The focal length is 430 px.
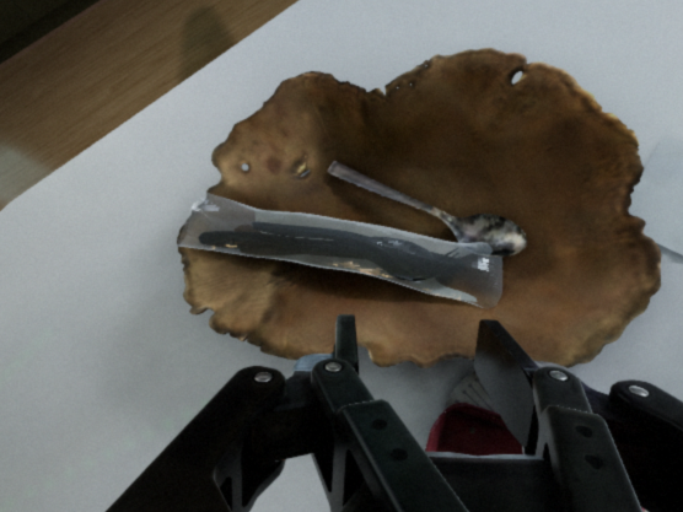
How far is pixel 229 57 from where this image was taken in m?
0.459

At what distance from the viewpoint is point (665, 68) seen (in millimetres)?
328

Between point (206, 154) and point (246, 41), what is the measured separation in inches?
5.76

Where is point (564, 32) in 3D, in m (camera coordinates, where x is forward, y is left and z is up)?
(0.362, -0.194, 0.195)

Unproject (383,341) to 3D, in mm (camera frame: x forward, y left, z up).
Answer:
(273, -26, -54)

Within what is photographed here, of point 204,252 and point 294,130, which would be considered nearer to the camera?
point 204,252

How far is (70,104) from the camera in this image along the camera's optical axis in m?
1.674

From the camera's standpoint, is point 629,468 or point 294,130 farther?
point 294,130

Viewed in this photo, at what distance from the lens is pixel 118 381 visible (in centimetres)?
35.7

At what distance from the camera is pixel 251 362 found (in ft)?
1.093

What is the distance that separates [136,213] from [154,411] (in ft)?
0.616

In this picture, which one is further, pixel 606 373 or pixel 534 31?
pixel 534 31

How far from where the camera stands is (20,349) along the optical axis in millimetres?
394

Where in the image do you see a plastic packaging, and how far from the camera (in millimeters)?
(256,238), 295 millimeters

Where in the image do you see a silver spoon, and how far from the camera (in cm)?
(468,230), 31.2 cm

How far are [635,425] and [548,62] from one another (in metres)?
0.338

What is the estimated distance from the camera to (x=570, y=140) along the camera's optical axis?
28.4 cm

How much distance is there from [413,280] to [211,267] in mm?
143

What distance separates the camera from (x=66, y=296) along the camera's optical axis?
401mm
